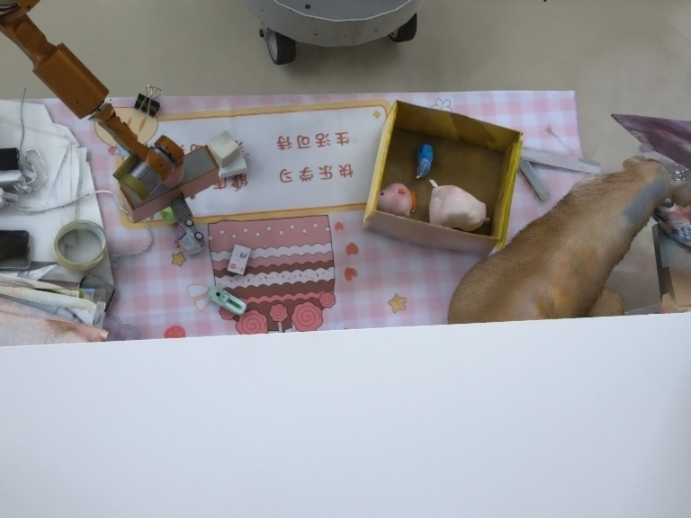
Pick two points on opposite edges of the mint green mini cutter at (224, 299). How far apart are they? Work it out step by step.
Real size: about 7.0 cm
Opposite edges: (210, 290), (244, 311)
Apparent size = sqrt((244 - 210)^2 + (311 - 290)^2) = 40 px
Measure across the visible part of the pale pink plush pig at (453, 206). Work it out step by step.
Real size: about 10.2 cm
Opposite edges: (430, 201), (485, 214)
Apparent size = sqrt((485 - 430)^2 + (214 - 201)^2) = 57 px
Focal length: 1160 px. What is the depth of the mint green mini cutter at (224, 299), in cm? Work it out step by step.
Distance from the camera = focal length * real size / apparent size = 1160 * 7.0 / 40 = 203.0 cm
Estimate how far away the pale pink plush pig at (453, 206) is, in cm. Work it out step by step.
Distance from the camera = focal length * real size / apparent size = 1160 * 10.2 / 57 = 207.6 cm
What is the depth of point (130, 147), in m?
1.68
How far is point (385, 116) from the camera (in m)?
2.14
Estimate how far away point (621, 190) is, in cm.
202.8
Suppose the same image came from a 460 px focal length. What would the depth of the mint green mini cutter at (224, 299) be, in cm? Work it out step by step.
Distance from the camera = focal length * real size / apparent size = 460 * 7.0 / 40 = 80.5 cm
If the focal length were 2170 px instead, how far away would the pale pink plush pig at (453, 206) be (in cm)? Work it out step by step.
Distance from the camera = focal length * real size / apparent size = 2170 * 10.2 / 57 = 388.3 cm
